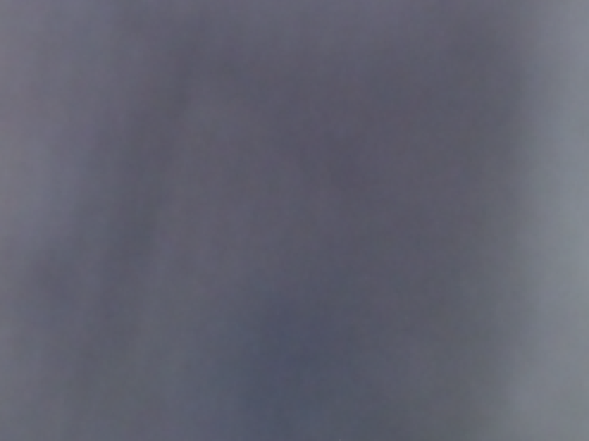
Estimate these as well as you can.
> How far does pixel (420, 125) lie from the point of view of this shot, in inches?
6.2
> Say whether pixel (418, 377) is located less than 4 inches from the camera that shot this. Return a boolean.
false
> What is the distance between pixel (418, 377) and pixel (420, 125), measured point to point, in inches?
1.2
> What is the distance between the camera and pixel (466, 346), in inches?
6.5
> Please give distance of pixel (265, 394) from pixel (466, 346). In inches, please.
0.9
